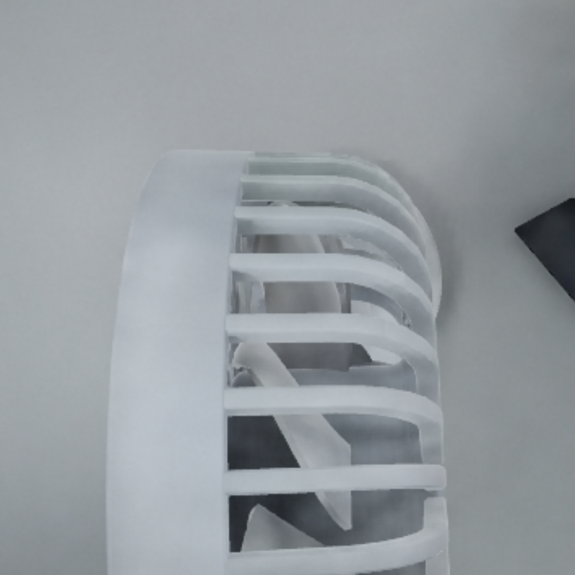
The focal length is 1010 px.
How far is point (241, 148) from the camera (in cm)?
30.6
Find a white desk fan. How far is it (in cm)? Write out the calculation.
Position in the image: (325, 333)
Opposite edges: (107, 424), (443, 424)
Size in the image = 443 - 107 = 336 px
Physical size: about 3.8 cm
Depth = focal length * physical size / size in the image = 1010 * 3.8 / 336 = 11.4 cm
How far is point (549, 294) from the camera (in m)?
0.318
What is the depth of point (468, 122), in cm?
30.4
